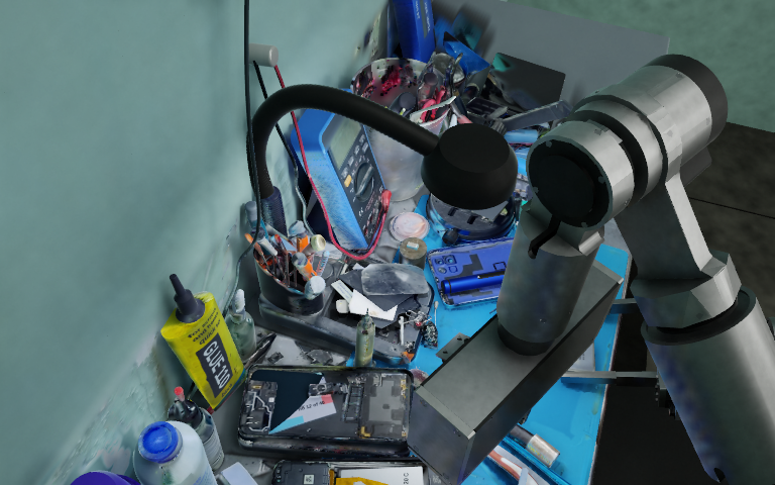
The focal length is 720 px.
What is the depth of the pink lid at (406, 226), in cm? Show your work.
True size ≈ 4.7 cm
Edges: (389, 228), (428, 224)
Apparent size = sqrt((428 - 389)^2 + (228 - 224)^2) = 39 px
Depth = focal length * true size / apparent size = 720 * 4.7 / 39 = 86.8 cm
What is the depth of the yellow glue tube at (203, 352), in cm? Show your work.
True size ≈ 5.2 cm
Edges: (183, 366), (230, 335)
Apparent size = sqrt((230 - 183)^2 + (366 - 335)^2) = 56 px
Depth = focal length * true size / apparent size = 720 * 5.2 / 56 = 66.9 cm
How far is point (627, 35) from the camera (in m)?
1.165
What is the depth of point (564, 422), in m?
0.733
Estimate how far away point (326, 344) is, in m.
0.774
